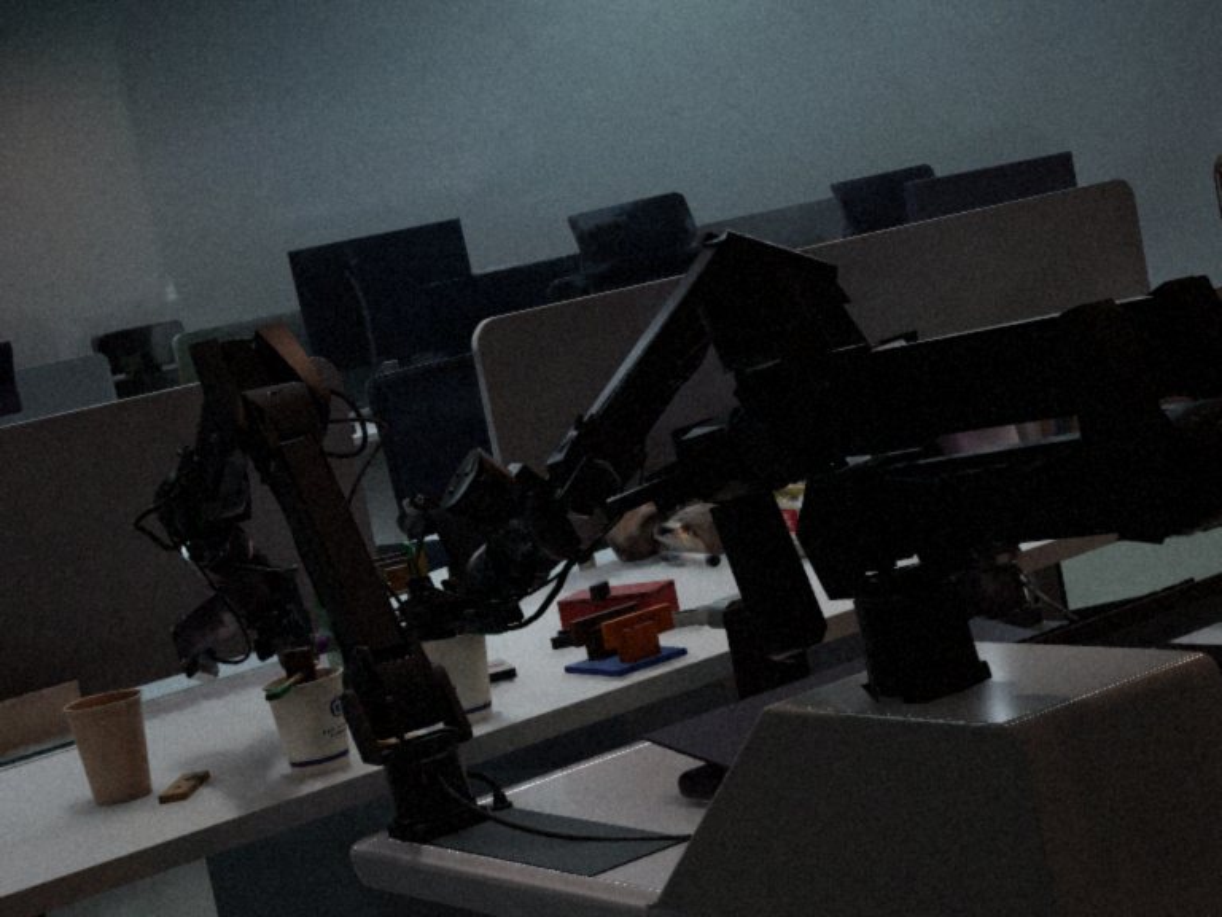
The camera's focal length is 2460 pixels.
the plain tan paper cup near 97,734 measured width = 0.06 m
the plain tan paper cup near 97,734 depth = 2.24 m
